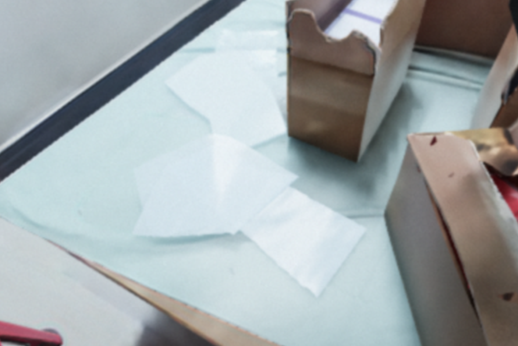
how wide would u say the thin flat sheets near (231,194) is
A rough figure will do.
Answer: 5 in
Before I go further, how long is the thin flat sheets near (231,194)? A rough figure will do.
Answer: 7 in
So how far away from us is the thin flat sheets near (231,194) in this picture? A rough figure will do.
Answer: 17 in
